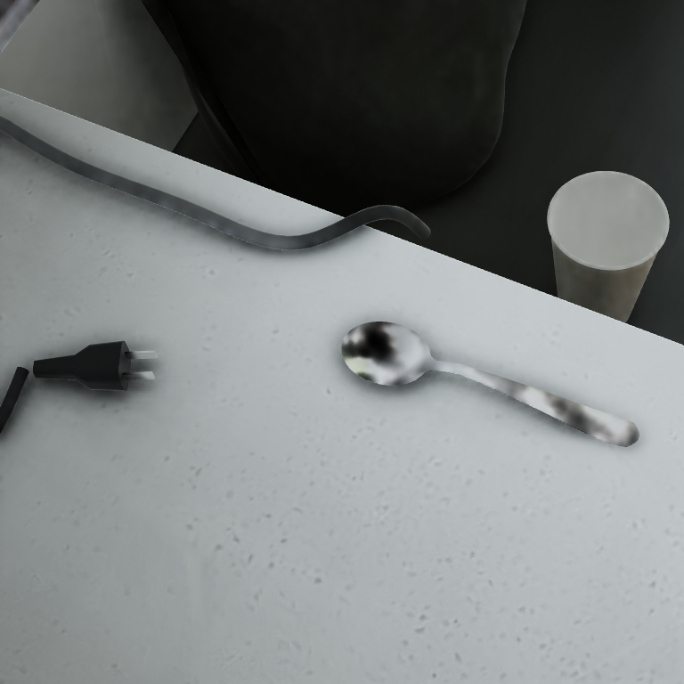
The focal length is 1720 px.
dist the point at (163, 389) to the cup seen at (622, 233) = 545 mm
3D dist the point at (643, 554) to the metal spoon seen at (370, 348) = 177 mm
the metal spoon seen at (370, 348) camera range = 900 mm
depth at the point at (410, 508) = 855 mm
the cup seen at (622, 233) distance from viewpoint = 1331 mm
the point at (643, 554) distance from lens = 837 mm
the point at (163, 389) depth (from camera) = 896 mm
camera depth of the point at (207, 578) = 840 mm
